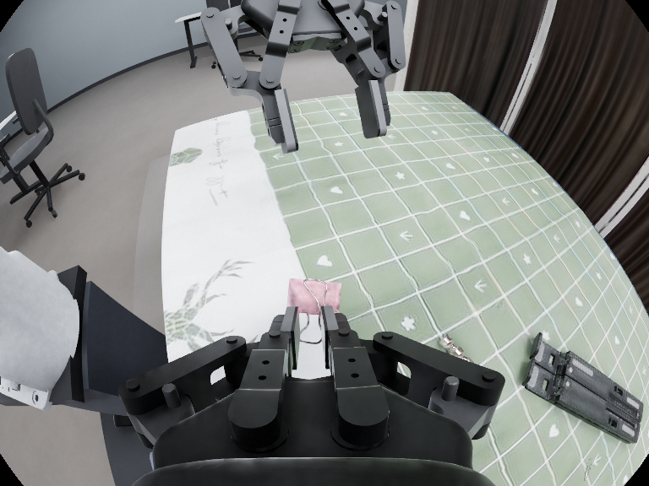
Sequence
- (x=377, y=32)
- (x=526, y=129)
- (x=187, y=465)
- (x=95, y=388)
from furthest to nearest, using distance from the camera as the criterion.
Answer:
(x=526, y=129) > (x=95, y=388) > (x=377, y=32) > (x=187, y=465)

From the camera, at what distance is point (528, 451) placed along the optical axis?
14.6cm

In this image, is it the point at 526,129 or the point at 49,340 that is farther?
the point at 526,129

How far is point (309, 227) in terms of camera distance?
29.9cm

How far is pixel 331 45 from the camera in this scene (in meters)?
0.14

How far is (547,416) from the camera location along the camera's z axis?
16.4 cm

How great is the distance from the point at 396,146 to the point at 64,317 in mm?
516

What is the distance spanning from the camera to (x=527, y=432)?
0.522ft

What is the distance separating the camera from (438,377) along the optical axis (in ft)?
0.26

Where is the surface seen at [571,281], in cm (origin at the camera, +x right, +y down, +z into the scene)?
(34.9, 5.4, 25.9)

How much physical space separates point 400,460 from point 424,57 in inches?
42.61

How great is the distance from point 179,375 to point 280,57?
0.16 metres

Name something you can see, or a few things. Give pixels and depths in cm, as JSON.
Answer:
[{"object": "black folding stand", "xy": [564, 379], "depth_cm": 17.2}]

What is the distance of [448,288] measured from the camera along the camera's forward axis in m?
0.26

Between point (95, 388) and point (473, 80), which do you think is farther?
point (473, 80)

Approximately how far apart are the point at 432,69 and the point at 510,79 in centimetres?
29.4

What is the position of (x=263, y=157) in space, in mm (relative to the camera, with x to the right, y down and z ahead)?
(-92, -129, 380)

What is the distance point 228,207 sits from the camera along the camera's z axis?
0.32m
